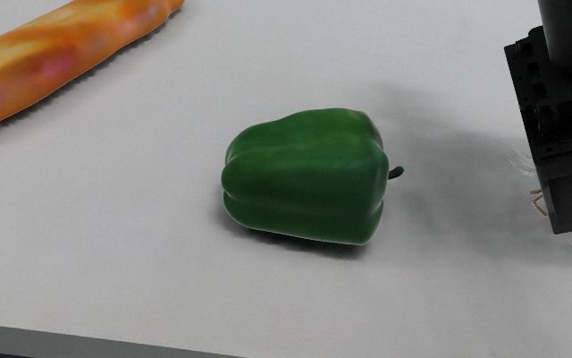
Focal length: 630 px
Prompt: Give me the depth of the green bell pepper seen at [290, 161]. Report lengths in cm.
Response: 33.1

Prompt: Give me the depth of pixel [467, 150]. Report lengths in cm.
Response: 46.4

Prompt: Give me the depth of pixel [102, 268]. Report lengths in cm.
Response: 33.6

Prompt: Give me the depth of pixel [340, 220]. Report lengths in cm.
Response: 34.3

Prompt: Give me the depth of pixel [500, 115]. Report lengths in cm.
Response: 50.7

Prompt: Give me the depth of pixel [313, 339]. Report lengths in cm.
Response: 32.2

Prompt: Would you say pixel [436, 272] or pixel [119, 12] is farther from the camera?
Response: pixel [119, 12]

Prompt: Between pixel [102, 268] and pixel [119, 12], what's the distance? Report lengths in cm.
Response: 22.7

